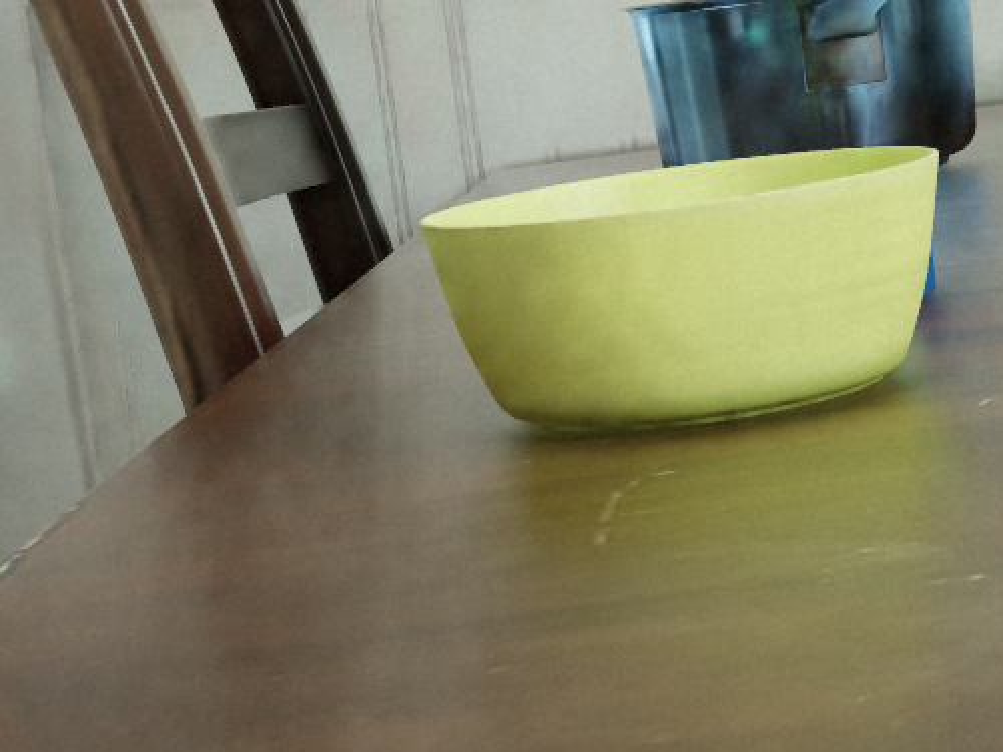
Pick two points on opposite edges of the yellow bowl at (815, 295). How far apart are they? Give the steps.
Physical size ≈ 10.6 cm
Edge pixels: (455, 326), (928, 263)
Size in pixels = sqrt((928 - 455)^2 + (326 - 263)^2) = 477 px
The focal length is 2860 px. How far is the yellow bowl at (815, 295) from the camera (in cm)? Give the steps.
Depth = focal length * physical size / size in pixels = 2860 * 10.6 / 477 = 63.6 cm
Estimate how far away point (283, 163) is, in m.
1.30
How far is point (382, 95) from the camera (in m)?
1.62
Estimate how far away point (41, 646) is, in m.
0.48
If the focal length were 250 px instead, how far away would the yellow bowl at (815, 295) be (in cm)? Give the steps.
Depth = focal length * physical size / size in pixels = 250 * 10.6 / 477 = 5.6 cm
